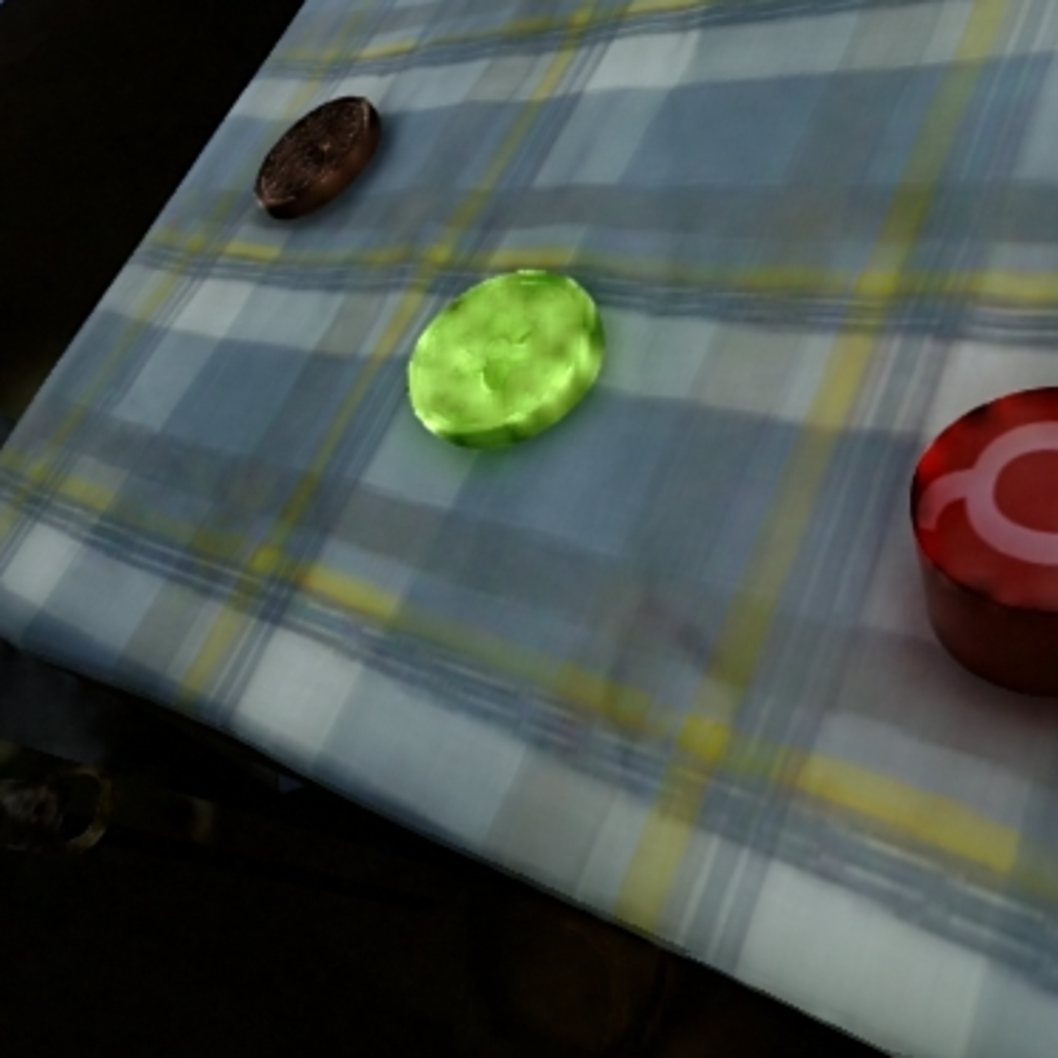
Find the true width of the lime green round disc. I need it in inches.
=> 1.8 inches.
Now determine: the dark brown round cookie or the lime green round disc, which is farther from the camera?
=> The dark brown round cookie.
